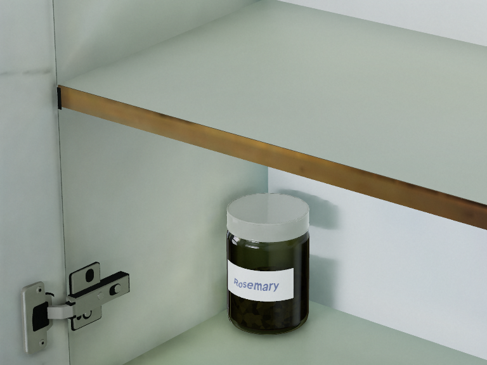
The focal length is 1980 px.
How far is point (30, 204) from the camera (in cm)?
164.6
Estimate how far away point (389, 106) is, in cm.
155.9
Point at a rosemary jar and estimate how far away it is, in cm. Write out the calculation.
Pixel: (271, 287)
Opposite edges: (227, 282), (309, 282)
Apparent size = 309 - 227 = 82 px
True size ≈ 7.6 cm
Depth = focal length * true size / apparent size = 1980 * 7.6 / 82 = 183.5 cm
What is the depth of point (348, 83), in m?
1.611
